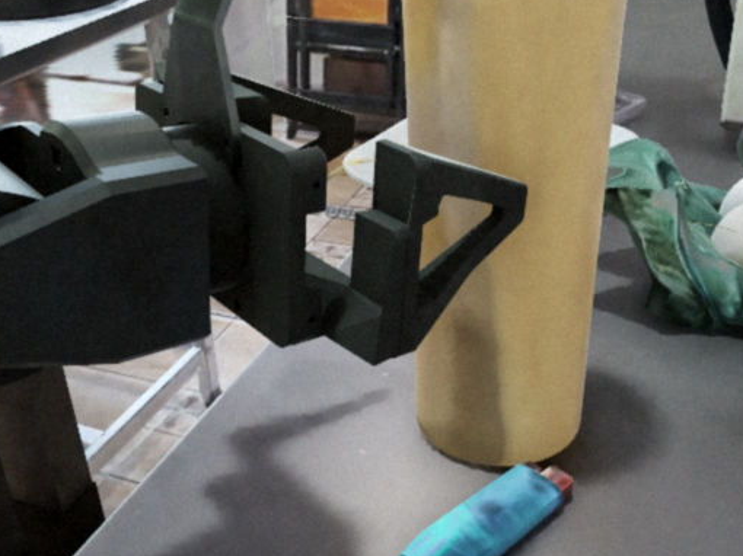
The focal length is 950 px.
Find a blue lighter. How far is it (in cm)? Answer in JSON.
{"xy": [487, 531], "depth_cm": 38.2}
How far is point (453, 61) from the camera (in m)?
0.340
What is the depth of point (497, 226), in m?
0.331
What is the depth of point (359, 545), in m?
0.395
